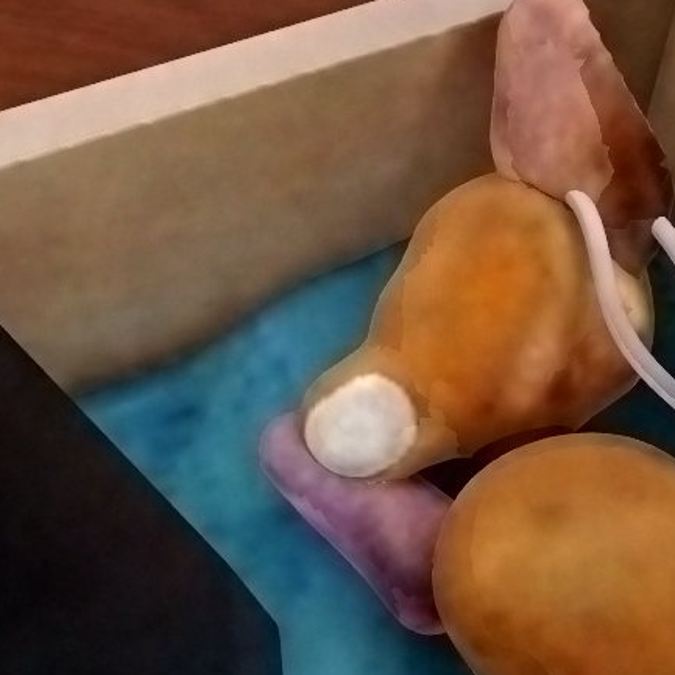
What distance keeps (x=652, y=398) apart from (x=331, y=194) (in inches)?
1.74

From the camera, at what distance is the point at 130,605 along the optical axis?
64 mm

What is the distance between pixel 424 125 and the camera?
11.7 cm

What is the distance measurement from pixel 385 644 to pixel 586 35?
0.07 metres

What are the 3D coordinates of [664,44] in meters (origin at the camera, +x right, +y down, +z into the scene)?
(0.038, -0.034, 0.119)

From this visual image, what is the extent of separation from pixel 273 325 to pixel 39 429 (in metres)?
0.08

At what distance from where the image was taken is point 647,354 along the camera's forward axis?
3.59 inches

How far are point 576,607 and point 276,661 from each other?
0.095ft

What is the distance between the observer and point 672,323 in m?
0.13

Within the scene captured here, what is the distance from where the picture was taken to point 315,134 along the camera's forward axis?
0.11m

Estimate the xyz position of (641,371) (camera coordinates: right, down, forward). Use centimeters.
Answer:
(2.7, 0.3, 9.1)

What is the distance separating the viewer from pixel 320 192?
4.76 inches

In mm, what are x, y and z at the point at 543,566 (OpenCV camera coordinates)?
(17, 19, 85)

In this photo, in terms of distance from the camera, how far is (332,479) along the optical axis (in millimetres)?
108

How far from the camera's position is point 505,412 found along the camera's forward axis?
101 mm

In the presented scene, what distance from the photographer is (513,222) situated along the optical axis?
101 millimetres
